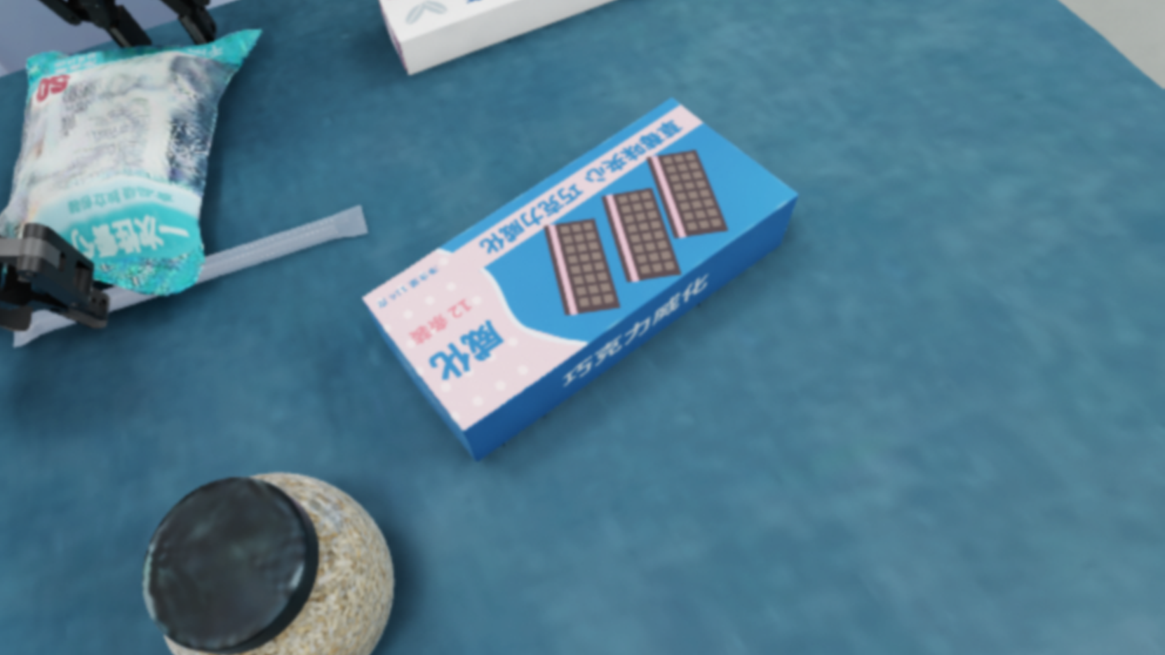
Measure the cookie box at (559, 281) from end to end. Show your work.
True span ~ 21.6 cm
Edges: (414, 383), (743, 153)
Span in pixels = sqrt((743 - 414)**2 + (383 - 153)**2) = 401 px
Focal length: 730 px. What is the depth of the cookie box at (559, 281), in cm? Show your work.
Depth = focal length * true span / span in pixels = 730 * 21.6 / 401 = 39.3 cm
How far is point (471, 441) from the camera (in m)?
0.356
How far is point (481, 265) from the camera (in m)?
0.385
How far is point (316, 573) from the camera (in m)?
0.287
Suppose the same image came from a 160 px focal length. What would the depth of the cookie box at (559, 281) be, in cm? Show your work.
Depth = focal length * true span / span in pixels = 160 * 21.6 / 401 = 8.6 cm
